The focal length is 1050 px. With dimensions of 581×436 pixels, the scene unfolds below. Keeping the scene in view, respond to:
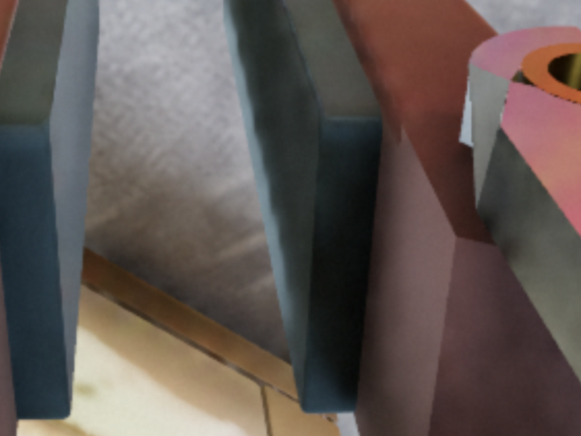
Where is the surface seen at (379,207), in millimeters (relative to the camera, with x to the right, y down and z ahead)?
(4, -1, 53)

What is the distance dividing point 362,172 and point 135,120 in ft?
0.30

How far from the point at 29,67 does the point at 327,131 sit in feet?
0.05

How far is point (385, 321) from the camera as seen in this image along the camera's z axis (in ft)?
0.17

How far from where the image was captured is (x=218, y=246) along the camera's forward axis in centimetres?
15.3

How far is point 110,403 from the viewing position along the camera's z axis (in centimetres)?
12.8

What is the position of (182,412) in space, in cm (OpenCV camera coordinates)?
(-1.4, 2.5, 13.8)

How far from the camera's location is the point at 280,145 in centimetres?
6.7

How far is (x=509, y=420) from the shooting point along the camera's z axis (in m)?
0.04

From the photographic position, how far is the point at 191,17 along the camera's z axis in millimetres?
134

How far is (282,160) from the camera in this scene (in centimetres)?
6.6

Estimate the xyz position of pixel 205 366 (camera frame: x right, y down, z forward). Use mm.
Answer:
(-12, 21, 149)

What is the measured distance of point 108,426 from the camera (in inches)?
4.92

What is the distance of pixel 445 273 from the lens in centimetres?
4.2

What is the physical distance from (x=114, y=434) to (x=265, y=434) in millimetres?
29
